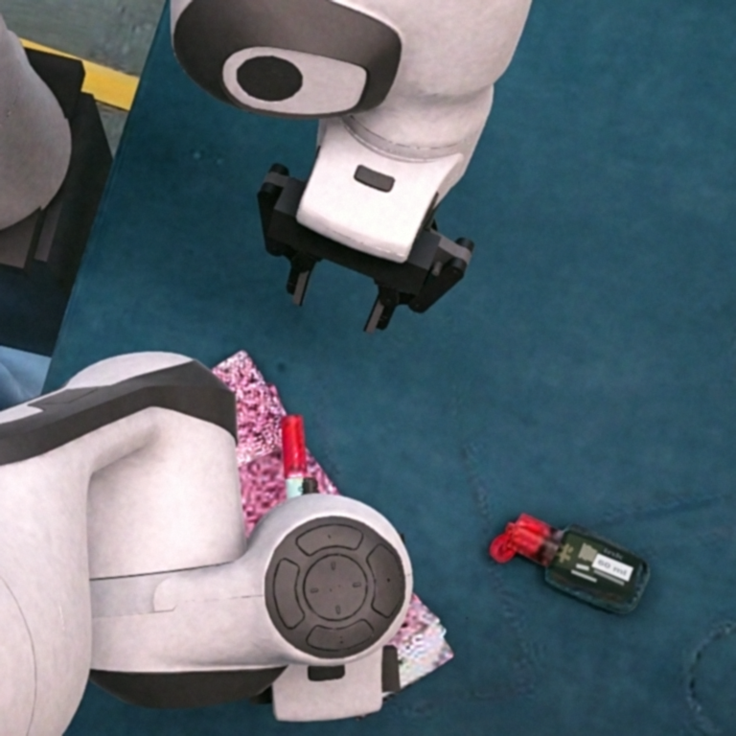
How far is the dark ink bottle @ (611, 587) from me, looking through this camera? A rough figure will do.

That's 1.12 metres.

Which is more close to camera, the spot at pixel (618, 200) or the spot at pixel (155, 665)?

It looks like the spot at pixel (155, 665) is nearer.

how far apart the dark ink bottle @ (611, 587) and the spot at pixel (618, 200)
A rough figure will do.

That's roughly 0.31 metres.

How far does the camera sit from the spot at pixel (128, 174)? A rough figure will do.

Close to 1.19 metres.

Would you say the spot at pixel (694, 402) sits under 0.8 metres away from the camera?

no

